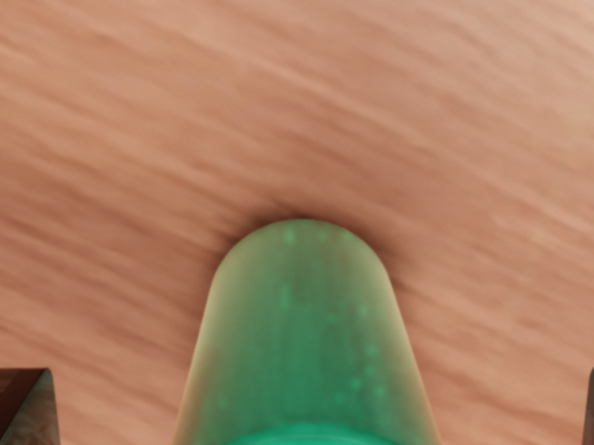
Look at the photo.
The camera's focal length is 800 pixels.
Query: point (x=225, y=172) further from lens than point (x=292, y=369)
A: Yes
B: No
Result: A
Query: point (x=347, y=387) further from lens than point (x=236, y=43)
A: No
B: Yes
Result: A
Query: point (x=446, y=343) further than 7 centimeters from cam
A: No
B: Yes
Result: B
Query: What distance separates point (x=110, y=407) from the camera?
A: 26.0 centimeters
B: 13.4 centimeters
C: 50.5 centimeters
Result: B
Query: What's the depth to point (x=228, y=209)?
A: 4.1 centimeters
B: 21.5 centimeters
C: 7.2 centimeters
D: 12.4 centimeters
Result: D
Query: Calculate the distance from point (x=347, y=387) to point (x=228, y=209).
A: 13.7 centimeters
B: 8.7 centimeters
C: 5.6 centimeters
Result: C
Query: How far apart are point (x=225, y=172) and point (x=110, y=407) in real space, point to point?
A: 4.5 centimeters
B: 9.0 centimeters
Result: A
